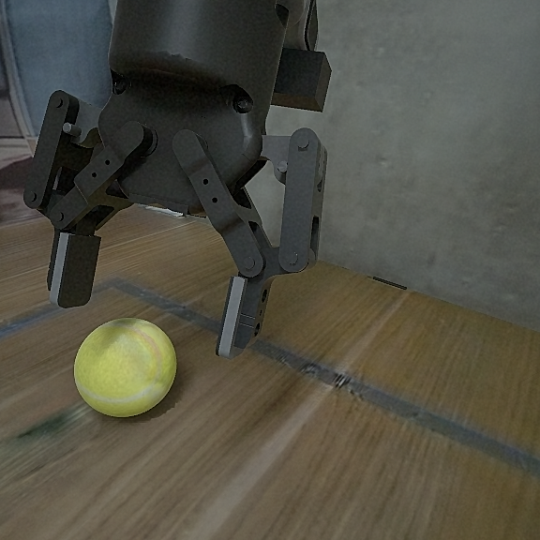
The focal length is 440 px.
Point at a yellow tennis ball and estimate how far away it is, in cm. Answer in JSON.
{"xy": [113, 356], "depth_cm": 27.0}
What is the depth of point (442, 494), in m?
0.27
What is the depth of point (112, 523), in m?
0.23
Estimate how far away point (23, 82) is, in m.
0.58
